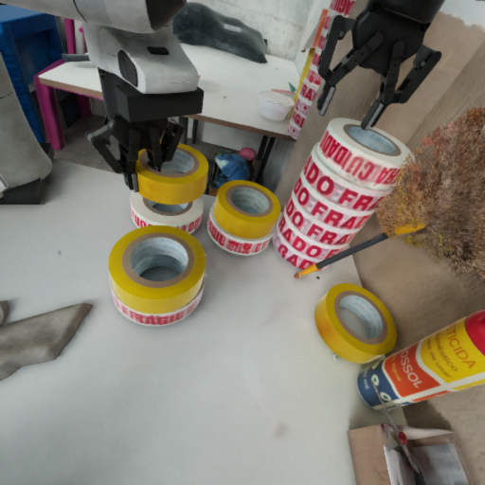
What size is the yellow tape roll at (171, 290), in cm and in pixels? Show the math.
Actual size ≈ 12.2 cm
Opposite edges: (109, 269), (204, 269)
Size in the image = 204 − 109 = 95 px
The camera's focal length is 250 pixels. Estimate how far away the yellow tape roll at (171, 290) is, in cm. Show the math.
Distance from the camera = focal length × actual size ÷ size in the image = 250 × 12.2 ÷ 95 = 32.1 cm
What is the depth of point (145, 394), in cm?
31.2
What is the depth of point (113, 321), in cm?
35.9
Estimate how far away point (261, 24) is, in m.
1.64
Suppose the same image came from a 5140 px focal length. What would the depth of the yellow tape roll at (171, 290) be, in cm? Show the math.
Distance from the camera = focal length × actual size ÷ size in the image = 5140 × 12.2 ÷ 95 = 660.1 cm
